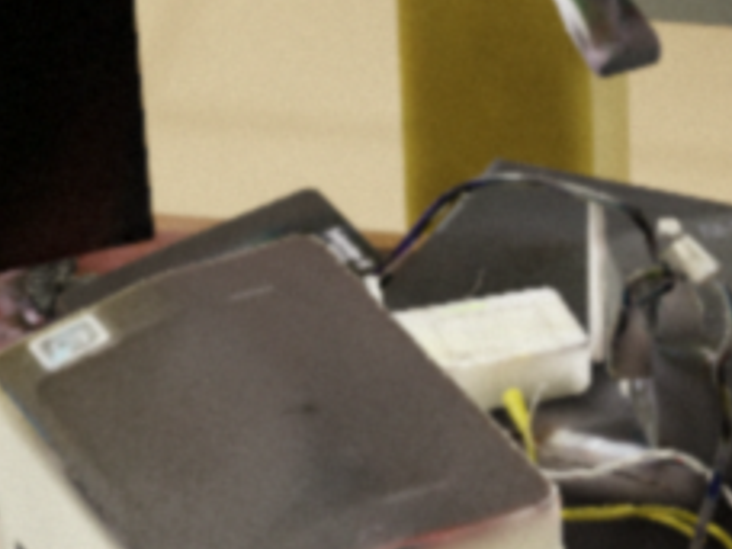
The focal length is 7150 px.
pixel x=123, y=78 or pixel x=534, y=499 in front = pixel x=534, y=499
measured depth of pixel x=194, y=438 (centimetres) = 407
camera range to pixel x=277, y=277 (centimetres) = 420
